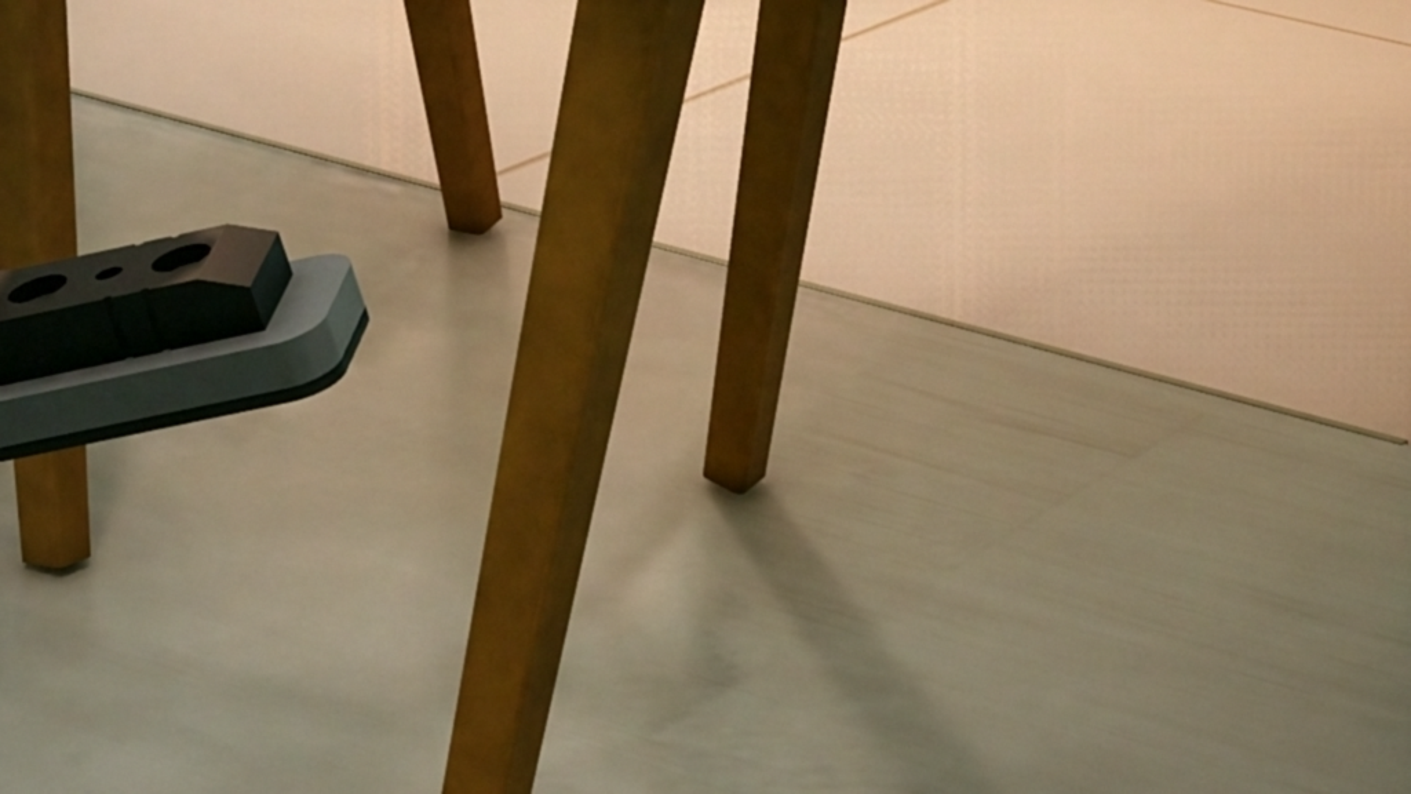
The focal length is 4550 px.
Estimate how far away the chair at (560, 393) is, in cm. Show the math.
True size ≈ 3.0 cm
Endpoints: (511, 383), (616, 406)
Apparent size = sqrt((616 - 511)^2 + (406 - 383)^2) = 107 px
Distance = focal length * true size / apparent size = 4550 * 3.0 / 107 = 127.6 cm
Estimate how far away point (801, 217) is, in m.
1.553
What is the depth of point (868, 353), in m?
1.761
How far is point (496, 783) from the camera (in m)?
1.237
